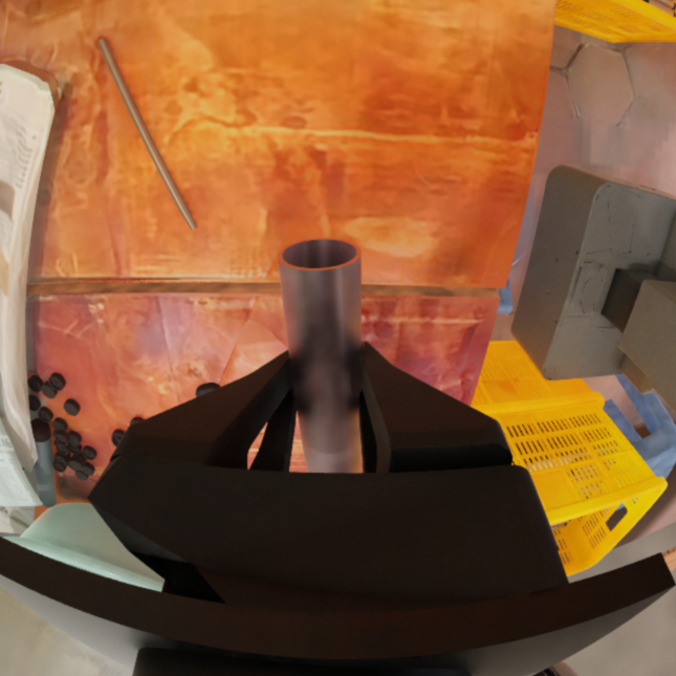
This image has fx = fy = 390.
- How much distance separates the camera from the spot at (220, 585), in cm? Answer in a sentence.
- From the lens, the spot at (220, 585) is about 4.1 cm away.
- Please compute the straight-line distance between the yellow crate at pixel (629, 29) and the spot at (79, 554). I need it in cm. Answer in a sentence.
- The yellow crate at pixel (629, 29) and the spot at (79, 554) are 126.0 cm apart.
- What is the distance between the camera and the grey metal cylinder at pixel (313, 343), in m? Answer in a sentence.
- The grey metal cylinder at pixel (313, 343) appears at a camera distance of 0.106 m.
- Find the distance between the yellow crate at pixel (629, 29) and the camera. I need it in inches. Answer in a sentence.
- Seen from the camera, the yellow crate at pixel (629, 29) lies at a depth of 19.4 in.
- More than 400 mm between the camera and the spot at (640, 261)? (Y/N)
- Y
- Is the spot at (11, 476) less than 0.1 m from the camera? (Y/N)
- N
